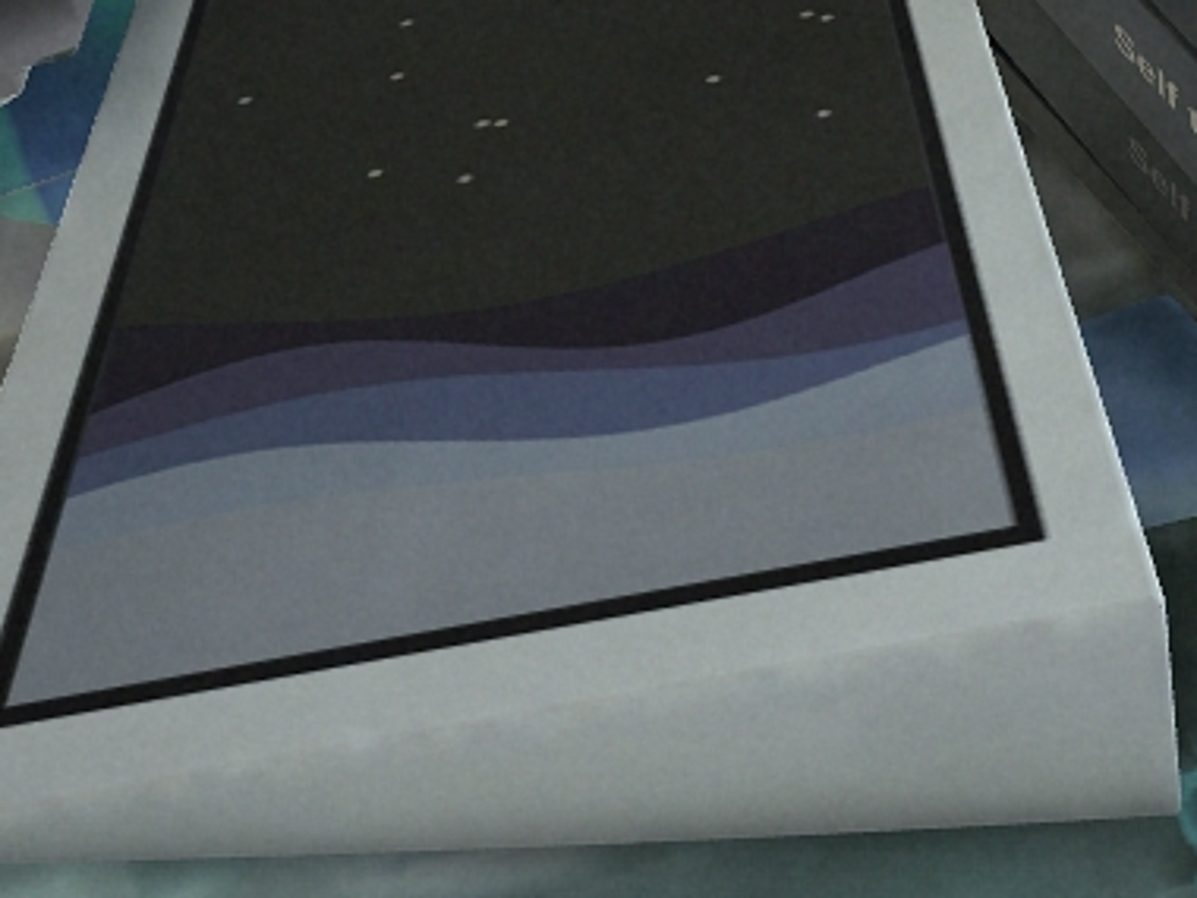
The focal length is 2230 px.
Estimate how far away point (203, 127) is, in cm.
23.5
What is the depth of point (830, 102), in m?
0.223
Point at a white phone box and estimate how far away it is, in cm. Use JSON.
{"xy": [719, 404], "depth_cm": 18.5}
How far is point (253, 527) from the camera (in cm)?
18.0
